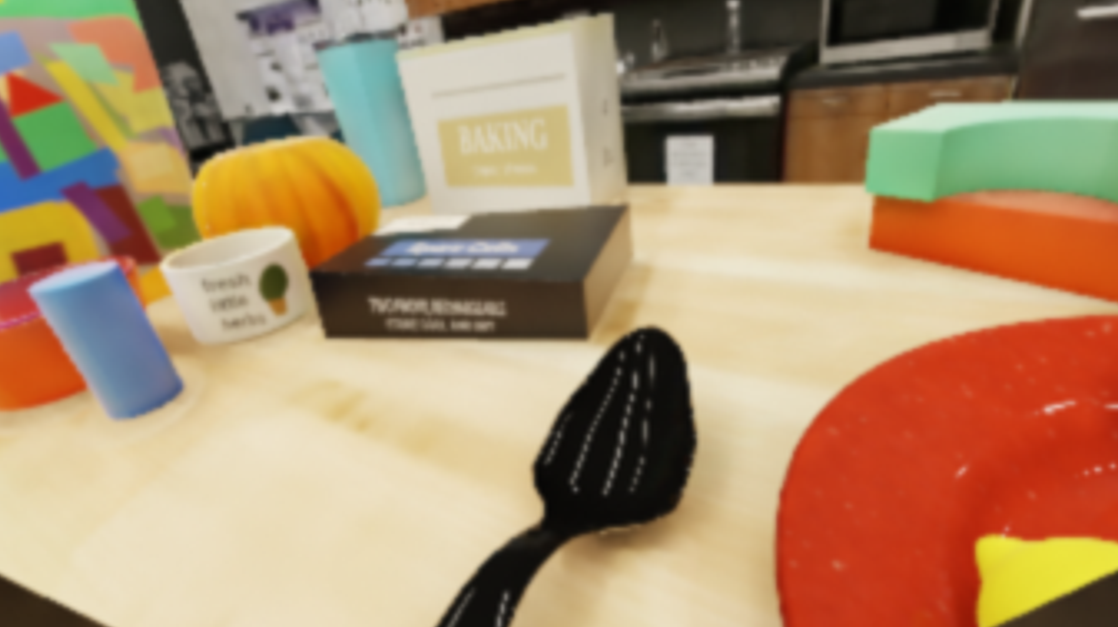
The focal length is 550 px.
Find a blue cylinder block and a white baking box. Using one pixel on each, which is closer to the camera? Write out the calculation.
Blue cylinder block: pixel (131, 383), depth ≈ 28.6 cm
White baking box: pixel (542, 97), depth ≈ 44.0 cm
Depths: 28.6 < 44.0
Closer: blue cylinder block
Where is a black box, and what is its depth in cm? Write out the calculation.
Position in the image: (399, 267)
Edge pixels: (312, 291), (626, 270)
Apparent size = √((626 − 312)² + (291 − 270)²) = 315 px
Real size ≈ 18.8 cm
Distance = focal length × real size ÷ apparent size = 550 × 18.8 ÷ 315 = 32.8 cm
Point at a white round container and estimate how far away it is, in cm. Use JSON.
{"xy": [204, 283], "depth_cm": 33.6}
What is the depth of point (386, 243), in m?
0.354
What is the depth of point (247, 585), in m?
0.182
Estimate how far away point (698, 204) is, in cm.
47.3
